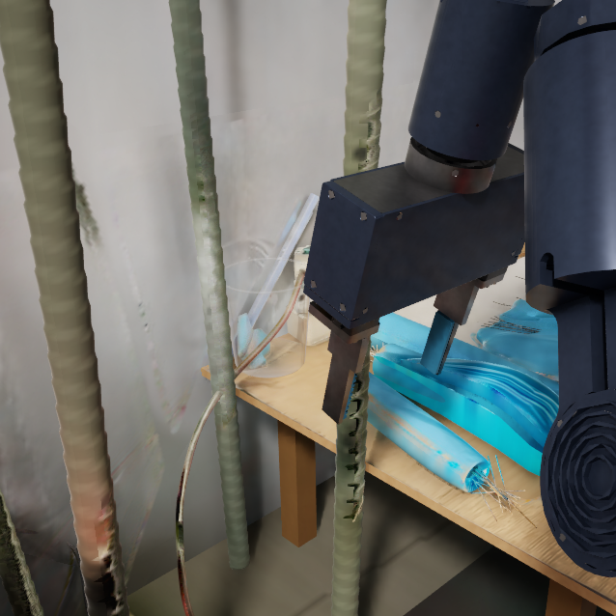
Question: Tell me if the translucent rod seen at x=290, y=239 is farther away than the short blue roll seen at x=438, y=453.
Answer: yes

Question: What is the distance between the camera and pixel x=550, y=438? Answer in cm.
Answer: approximately 34.0 cm

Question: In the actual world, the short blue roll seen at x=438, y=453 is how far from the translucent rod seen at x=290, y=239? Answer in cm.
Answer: approximately 31.8 cm

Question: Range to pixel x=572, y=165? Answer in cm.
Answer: approximately 32.2 cm

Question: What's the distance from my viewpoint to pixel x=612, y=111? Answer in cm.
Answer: approximately 31.9 cm

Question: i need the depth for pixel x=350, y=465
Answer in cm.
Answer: approximately 65.6 cm

